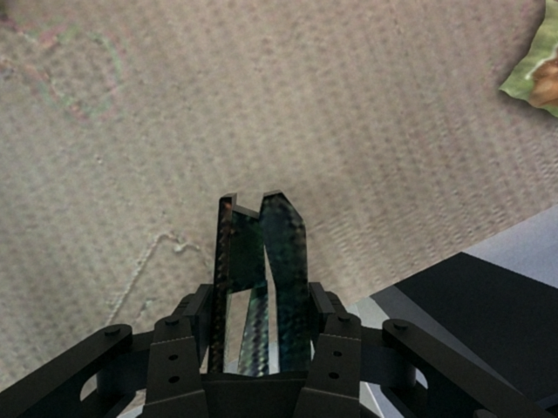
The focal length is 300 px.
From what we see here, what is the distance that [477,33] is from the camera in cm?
21.5

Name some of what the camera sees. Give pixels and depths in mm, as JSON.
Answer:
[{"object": "green snack wrapper", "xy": [554, 54], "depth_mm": 200}]

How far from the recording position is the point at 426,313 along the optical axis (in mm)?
416

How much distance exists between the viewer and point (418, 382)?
10.4 cm

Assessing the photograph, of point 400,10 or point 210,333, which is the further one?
point 400,10

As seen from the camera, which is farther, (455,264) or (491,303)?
(455,264)

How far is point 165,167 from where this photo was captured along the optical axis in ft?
0.702

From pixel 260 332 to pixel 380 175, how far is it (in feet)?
0.477

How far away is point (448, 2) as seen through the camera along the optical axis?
0.211m

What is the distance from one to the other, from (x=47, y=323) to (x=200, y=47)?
0.235 m

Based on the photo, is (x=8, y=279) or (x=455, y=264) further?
(x=455, y=264)

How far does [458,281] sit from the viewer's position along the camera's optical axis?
0.456 meters

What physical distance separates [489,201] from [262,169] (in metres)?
0.175

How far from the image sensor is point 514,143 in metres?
0.225

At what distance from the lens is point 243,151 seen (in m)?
0.215

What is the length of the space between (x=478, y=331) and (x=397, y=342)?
33.4 centimetres

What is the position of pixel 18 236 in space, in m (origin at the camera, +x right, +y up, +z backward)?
(-0.191, -0.020, -0.214)

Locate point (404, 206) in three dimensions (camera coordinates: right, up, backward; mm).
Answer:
(95, 2, -226)
